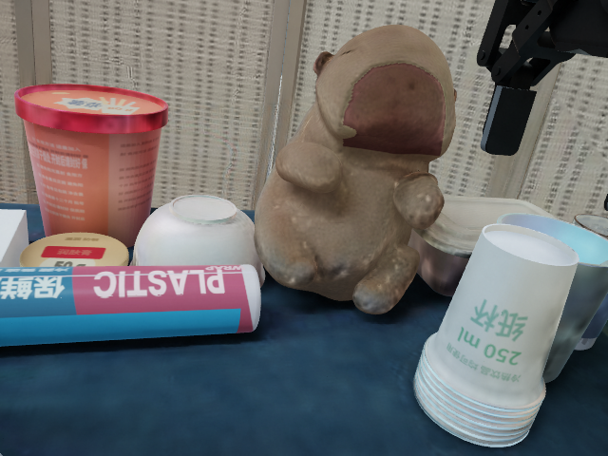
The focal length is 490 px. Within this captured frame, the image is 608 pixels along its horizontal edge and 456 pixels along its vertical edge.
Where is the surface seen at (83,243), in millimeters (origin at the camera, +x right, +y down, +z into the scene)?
(-170, 12, 374)

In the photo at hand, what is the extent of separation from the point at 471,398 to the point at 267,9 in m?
0.901

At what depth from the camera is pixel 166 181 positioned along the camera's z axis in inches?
42.63

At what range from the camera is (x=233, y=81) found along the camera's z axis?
40.15 inches

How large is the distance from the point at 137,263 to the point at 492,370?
258 mm

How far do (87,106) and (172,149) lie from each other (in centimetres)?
68.7

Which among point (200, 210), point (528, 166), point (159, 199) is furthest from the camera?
point (159, 199)

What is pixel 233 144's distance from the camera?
1.070m

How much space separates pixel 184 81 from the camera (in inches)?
39.72

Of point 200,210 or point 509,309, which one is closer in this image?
point 509,309

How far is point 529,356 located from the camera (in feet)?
0.854

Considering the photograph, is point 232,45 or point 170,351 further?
point 232,45

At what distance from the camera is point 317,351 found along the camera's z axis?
13.20 inches

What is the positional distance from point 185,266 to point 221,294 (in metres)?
0.032

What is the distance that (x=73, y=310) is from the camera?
28.0 centimetres

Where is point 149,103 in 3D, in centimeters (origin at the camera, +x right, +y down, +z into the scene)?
(-13.7, -11.1, 43.2)

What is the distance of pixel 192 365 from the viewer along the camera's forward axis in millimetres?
303
